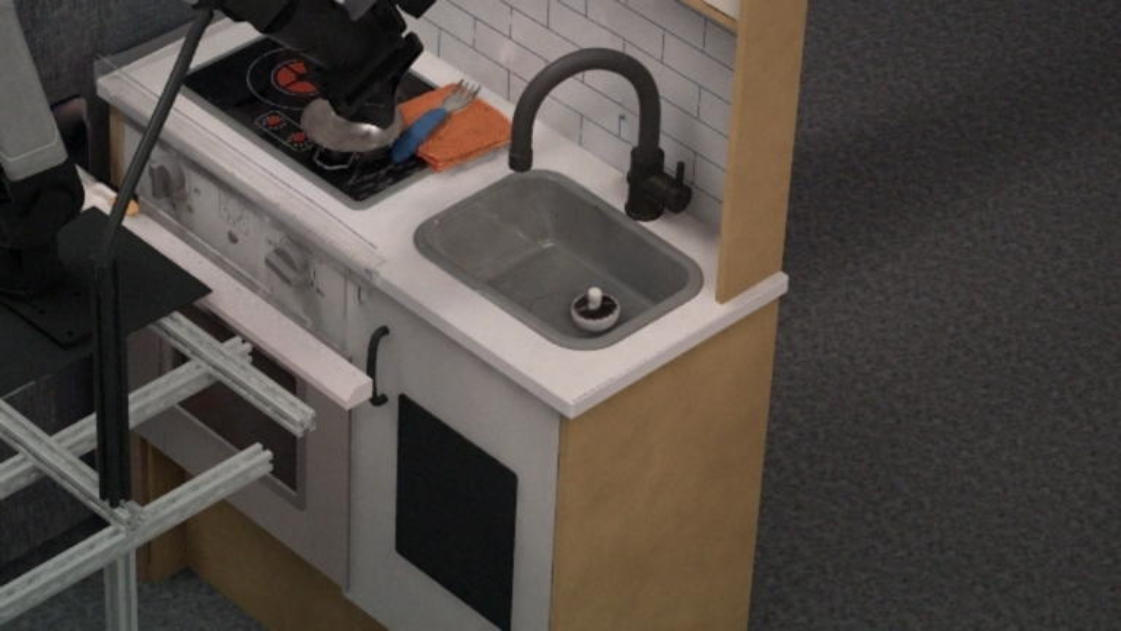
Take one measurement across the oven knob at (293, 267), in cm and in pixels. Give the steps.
True size ≈ 4.3 cm
Edge pixels: (274, 248), (306, 280)
Size in the image = √((306 - 274)² + (280 - 248)²) = 45 px
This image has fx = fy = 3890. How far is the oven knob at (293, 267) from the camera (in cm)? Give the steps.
Distance from the camera = focal length · true size / size in the image = 3890 · 4.3 / 45 = 371.7 cm
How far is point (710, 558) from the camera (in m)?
3.75
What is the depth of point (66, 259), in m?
3.55
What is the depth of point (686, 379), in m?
3.56
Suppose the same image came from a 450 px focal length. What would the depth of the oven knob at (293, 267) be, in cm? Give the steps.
Distance from the camera = focal length · true size / size in the image = 450 · 4.3 / 45 = 43.0 cm
